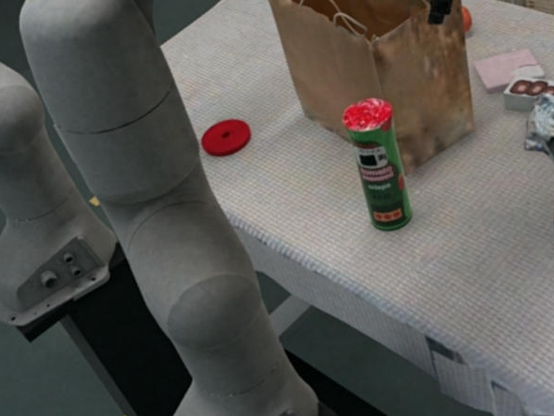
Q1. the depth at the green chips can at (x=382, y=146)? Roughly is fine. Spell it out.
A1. Four feet

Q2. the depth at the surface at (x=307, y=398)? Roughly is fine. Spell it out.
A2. Four feet

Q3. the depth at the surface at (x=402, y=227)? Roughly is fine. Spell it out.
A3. Four feet

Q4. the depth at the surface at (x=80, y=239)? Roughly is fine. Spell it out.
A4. Four feet

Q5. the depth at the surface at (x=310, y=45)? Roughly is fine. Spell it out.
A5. Five feet

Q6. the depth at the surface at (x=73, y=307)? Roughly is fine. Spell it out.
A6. Five feet

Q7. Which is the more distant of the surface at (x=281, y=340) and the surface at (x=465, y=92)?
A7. The surface at (x=281, y=340)

